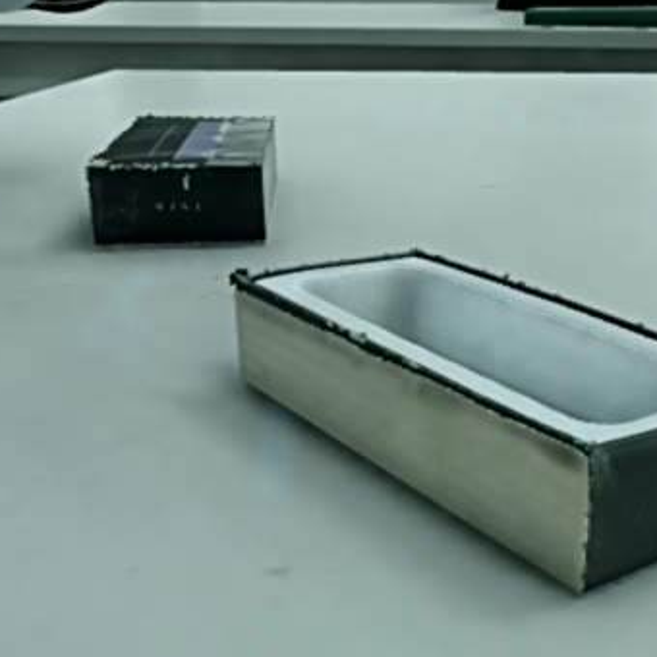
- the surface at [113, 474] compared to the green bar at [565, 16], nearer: The surface at [113, 474].
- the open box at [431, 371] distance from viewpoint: 17 centimeters.
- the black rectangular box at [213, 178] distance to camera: 34 centimeters.
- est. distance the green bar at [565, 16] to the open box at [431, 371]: 90 centimeters.
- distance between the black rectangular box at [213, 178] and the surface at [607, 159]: 22 centimeters.
